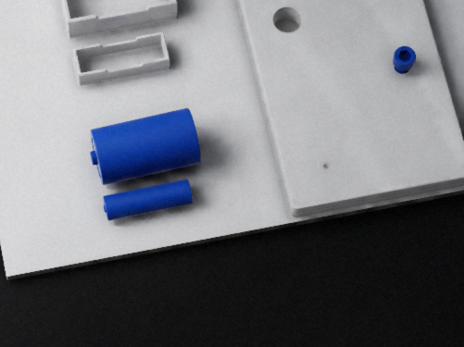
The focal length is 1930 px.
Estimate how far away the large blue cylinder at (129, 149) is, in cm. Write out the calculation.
Real size ~ 6.2 cm
Edge pixels: (90, 158), (197, 134)
Size in pixels = sqrt((197 - 90)**2 + (158 - 134)**2) = 110 px
Distance from the camera = focal length * real size / size in pixels = 1930 * 6.2 / 110 = 108.8 cm
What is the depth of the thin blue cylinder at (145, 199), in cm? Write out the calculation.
Real size ~ 5.1 cm
Edge pixels: (103, 208), (190, 191)
Size in pixels = sqrt((190 - 103)**2 + (208 - 191)**2) = 89 px
Distance from the camera = focal length * real size / size in pixels = 1930 * 5.1 / 89 = 110.6 cm
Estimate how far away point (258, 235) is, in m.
1.106
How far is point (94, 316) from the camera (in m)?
1.090
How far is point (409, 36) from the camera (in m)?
1.131
